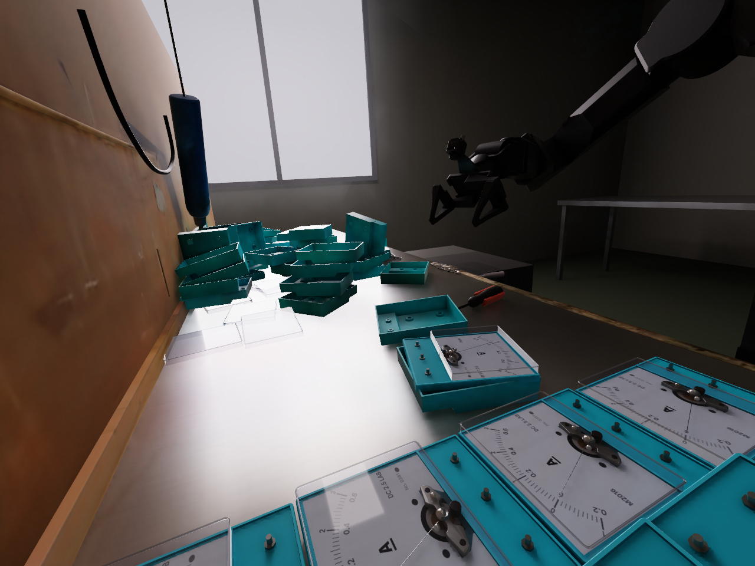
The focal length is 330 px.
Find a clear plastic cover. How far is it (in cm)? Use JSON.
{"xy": [288, 322], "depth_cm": 49.6}
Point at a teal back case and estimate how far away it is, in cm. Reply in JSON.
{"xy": [345, 249], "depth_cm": 69.0}
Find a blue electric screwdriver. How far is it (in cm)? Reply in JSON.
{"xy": [189, 145], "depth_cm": 64.8}
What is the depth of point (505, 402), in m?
0.299
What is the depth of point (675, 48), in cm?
57.5
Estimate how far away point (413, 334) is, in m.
0.412
